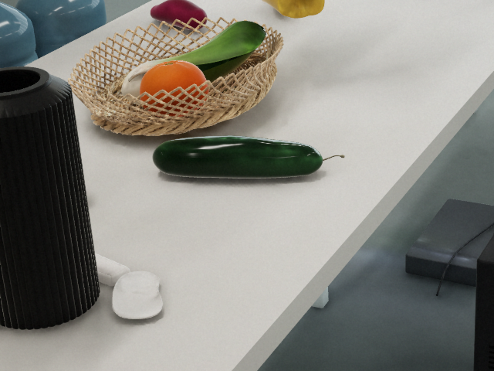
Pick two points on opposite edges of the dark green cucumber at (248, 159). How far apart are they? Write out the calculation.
Physical span ≈ 4.2 cm
Endpoints: (248, 136), (248, 178)
Apparent span = 178 - 136 = 42 px
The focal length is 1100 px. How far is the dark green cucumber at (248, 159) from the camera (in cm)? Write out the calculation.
Depth = focal length · physical span / apparent span = 1100 · 4.2 / 42 = 110.0 cm
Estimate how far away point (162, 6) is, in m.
1.588
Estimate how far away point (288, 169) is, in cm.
108.8
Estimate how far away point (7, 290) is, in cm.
86.0
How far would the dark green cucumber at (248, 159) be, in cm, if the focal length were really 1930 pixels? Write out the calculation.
Depth = focal length · physical span / apparent span = 1930 · 4.2 / 42 = 193.0 cm
